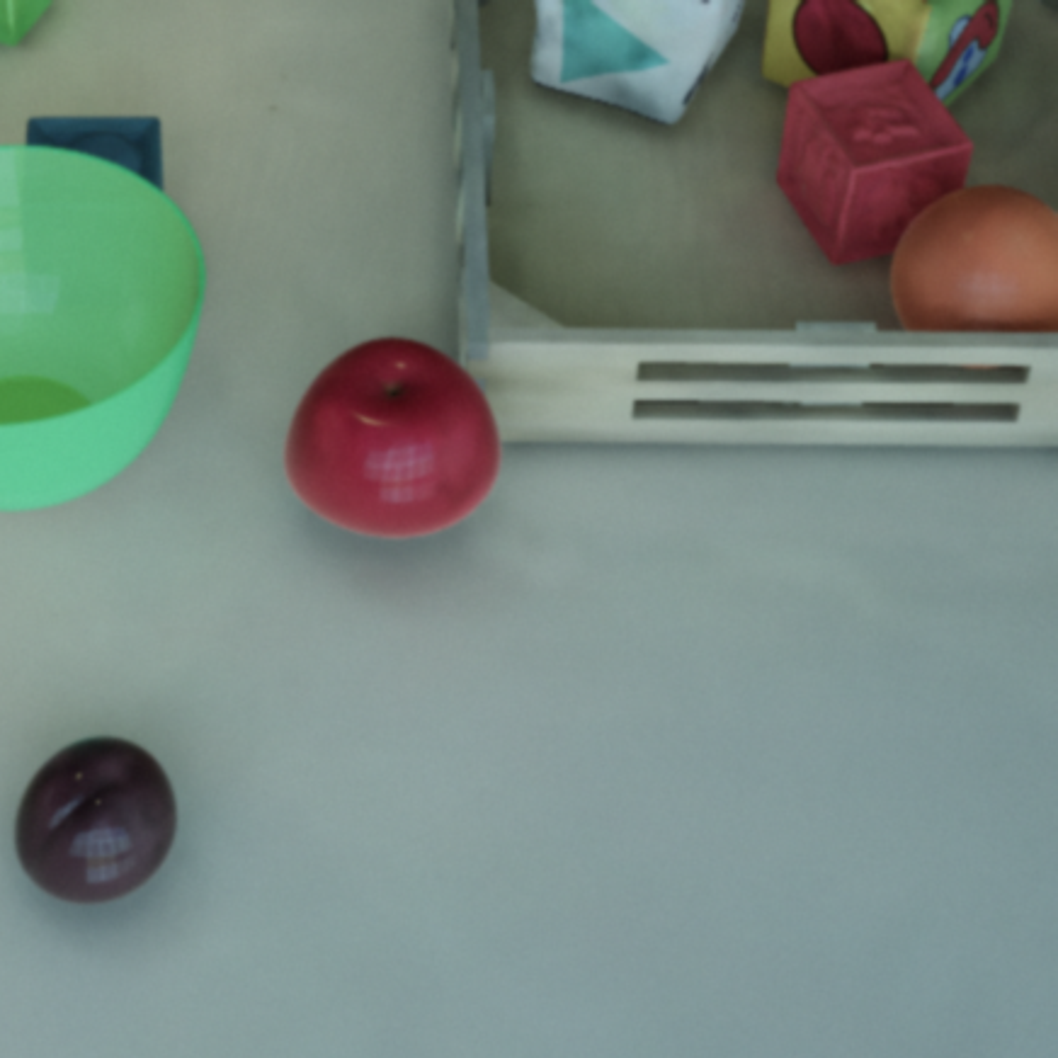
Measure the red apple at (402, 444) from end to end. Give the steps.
Actual size ≈ 7.8 cm
Edge pixels: (303, 395), (492, 489)
Size in the image = √((492 - 303)² + (489 - 395)²) = 211 px
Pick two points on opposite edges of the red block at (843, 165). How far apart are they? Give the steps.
Actual size ≈ 7.5 cm
Edge pixels: (791, 205), (937, 97)
Size in the image = √((937 - 791)² + (205 - 97)²) = 182 px
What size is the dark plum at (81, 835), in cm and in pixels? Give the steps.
Actual size ≈ 5.9 cm
Edge pixels: (34, 884), (157, 760)
Size in the image = √((157 - 34)² + (884 - 760)²) = 175 px
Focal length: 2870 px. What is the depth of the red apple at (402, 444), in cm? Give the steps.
Depth = focal length · actual size / size in the image = 2870 · 7.8 / 211 = 106.1 cm
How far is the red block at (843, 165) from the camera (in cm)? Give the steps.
Depth = focal length · actual size / size in the image = 2870 · 7.5 / 182 = 118.3 cm
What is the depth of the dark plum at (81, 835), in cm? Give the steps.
Depth = focal length · actual size / size in the image = 2870 · 5.9 / 175 = 96.8 cm
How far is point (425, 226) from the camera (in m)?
1.213
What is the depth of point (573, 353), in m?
1.091
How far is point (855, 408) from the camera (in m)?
1.120
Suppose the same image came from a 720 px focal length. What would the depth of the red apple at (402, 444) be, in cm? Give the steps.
Depth = focal length · actual size / size in the image = 720 · 7.8 / 211 = 26.6 cm
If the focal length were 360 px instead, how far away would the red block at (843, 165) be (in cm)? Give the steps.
Depth = focal length · actual size / size in the image = 360 · 7.5 / 182 = 14.8 cm
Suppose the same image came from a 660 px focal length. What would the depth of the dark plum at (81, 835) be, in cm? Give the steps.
Depth = focal length · actual size / size in the image = 660 · 5.9 / 175 = 22.3 cm
